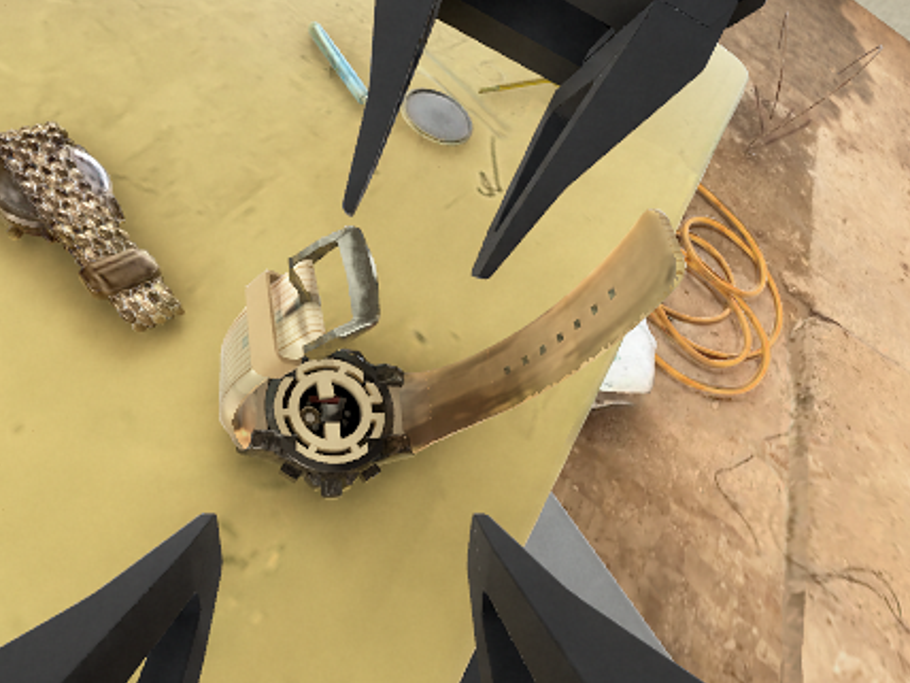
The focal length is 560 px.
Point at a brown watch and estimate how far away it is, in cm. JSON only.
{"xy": [28, 190], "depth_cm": 17.2}
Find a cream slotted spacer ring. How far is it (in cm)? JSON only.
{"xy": [281, 413], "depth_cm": 16.9}
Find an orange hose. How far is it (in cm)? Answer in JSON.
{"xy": [721, 360], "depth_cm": 127.9}
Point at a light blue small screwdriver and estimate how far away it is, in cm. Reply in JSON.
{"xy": [319, 30], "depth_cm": 26.8}
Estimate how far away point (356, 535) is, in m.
0.170
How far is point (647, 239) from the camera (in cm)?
12.0
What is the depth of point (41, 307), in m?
0.171
